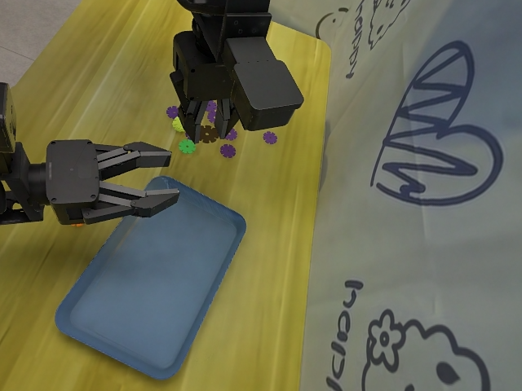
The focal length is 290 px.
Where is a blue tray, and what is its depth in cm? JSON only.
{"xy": [165, 304], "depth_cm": 45.3}
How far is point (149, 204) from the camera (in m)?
0.333
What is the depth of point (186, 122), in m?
0.359
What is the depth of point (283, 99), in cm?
22.3
